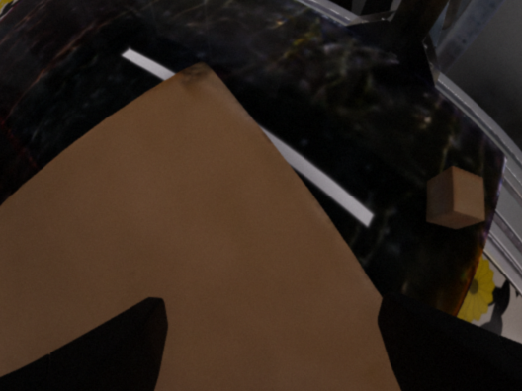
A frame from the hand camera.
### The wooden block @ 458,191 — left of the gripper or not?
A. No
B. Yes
A

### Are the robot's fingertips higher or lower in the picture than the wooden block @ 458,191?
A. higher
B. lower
B

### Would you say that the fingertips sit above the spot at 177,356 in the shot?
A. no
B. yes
B

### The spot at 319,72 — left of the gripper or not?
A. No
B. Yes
A

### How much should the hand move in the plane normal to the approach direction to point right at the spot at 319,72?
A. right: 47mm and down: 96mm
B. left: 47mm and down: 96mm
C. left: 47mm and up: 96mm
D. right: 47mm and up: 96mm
D

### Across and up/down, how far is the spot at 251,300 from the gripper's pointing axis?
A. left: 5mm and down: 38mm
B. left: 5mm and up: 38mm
A

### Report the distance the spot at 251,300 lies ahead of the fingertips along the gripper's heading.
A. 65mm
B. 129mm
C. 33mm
A

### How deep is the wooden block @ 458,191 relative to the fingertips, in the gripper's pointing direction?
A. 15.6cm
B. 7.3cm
B

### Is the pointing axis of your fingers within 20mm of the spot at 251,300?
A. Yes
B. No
B

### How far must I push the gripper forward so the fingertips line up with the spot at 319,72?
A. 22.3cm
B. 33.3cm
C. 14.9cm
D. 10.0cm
C

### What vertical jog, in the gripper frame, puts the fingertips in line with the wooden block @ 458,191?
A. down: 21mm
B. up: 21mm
B

